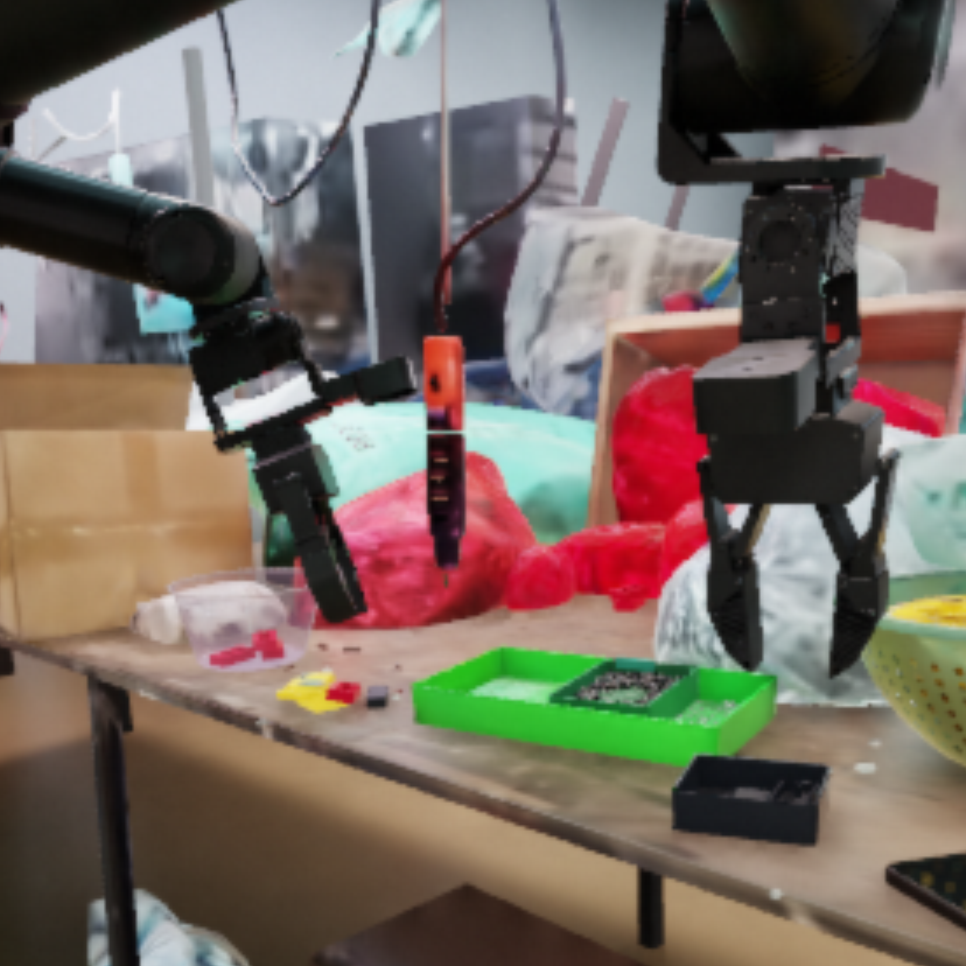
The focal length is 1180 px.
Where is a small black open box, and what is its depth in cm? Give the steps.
Pixel: (701, 810)
Edge pixels: (672, 789), (829, 806)
Span in the image = √((829 − 672)² + (806 − 789)²) = 158 px
True span ≈ 8.9 cm
Distance = focal length × true span ÷ span in the image = 1180 × 8.9 ÷ 158 = 66.5 cm
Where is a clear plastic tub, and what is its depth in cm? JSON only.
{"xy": [222, 607], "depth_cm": 114.0}
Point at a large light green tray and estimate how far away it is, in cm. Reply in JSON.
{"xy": [449, 701], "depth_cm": 93.4}
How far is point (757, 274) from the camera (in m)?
0.586
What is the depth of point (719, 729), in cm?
80.0
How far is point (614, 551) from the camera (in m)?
1.370
